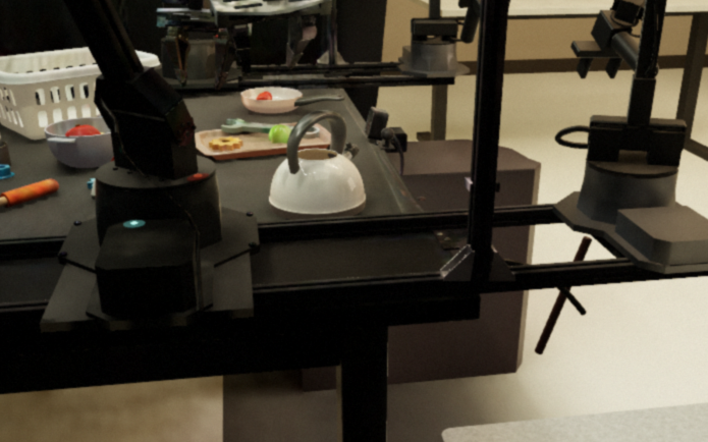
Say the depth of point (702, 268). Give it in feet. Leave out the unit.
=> 2.6
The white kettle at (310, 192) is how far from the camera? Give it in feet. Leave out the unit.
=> 3.2
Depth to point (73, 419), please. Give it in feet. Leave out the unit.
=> 6.2
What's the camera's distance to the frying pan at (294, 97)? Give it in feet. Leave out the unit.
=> 5.2
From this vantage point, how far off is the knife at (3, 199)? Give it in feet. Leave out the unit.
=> 3.4
